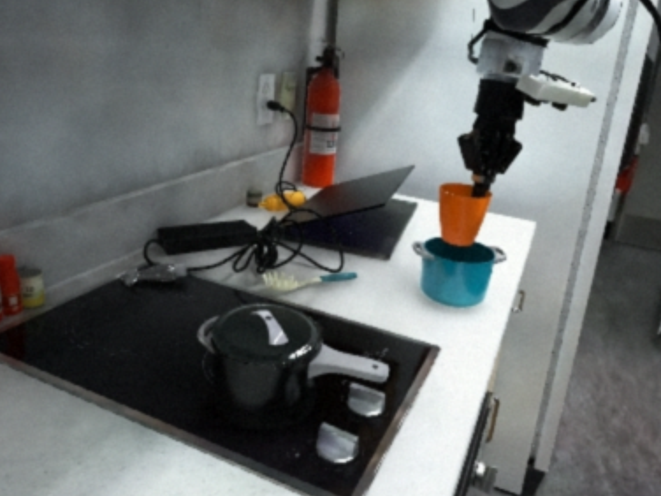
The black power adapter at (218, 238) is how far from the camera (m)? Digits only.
0.970
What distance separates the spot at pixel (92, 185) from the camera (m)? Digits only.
0.848
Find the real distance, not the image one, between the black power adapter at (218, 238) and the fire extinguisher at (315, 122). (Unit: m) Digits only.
0.504
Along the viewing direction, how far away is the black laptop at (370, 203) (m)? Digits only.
0.995
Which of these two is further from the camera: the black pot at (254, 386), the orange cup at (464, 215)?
orange cup
